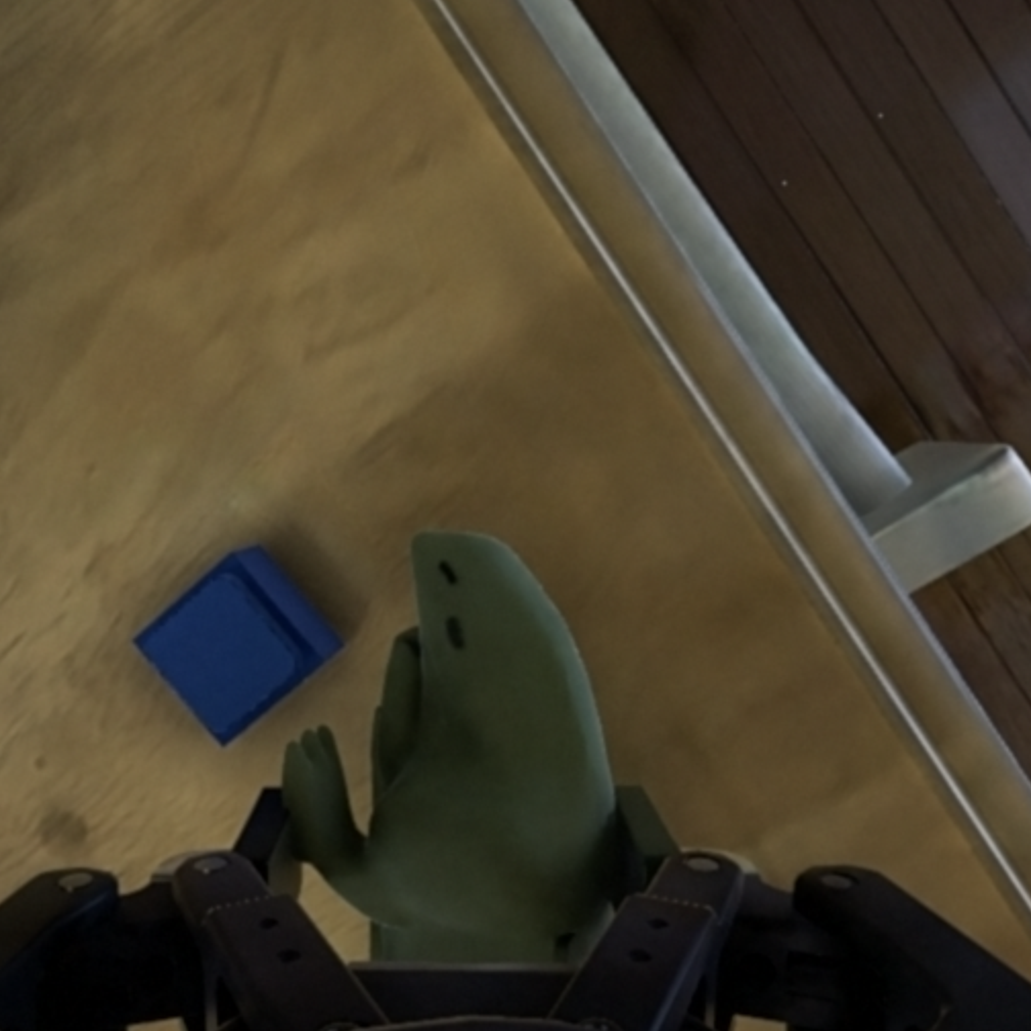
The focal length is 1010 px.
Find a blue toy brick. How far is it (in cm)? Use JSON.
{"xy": [215, 663], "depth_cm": 22.0}
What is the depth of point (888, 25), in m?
1.011
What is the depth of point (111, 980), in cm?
14.6
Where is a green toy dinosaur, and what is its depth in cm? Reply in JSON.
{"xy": [514, 733], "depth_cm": 17.6}
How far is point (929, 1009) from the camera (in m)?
0.120
